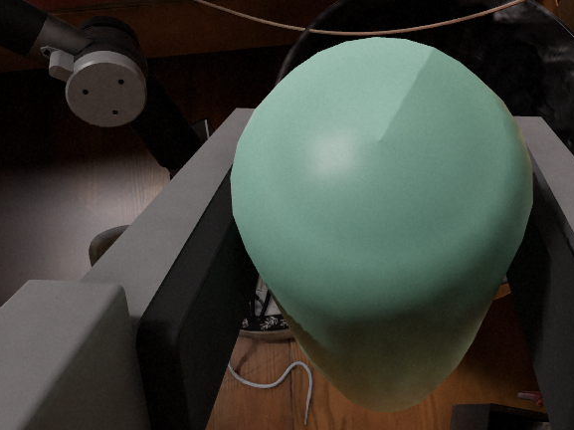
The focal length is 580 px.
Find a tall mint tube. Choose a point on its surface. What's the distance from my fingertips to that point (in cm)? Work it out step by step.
Where the fingertips would meet: at (385, 158), depth ≈ 8.3 cm
Tall mint tube: at (397, 242), depth ≈ 4.1 cm
Ahead = object depth − fingertip depth = 4.1 − 8.3 = -4.2 cm
Right of the fingertips ≈ -0.1 cm
Down from the fingertips ≈ 0.6 cm
Straight-line distance = √(ahead² + right² + down²) = √((-4.2)² + (-0.1)² + 0.6²) = 4.2 cm
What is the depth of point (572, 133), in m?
0.515
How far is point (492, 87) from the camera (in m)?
0.610
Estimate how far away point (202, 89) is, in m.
0.817
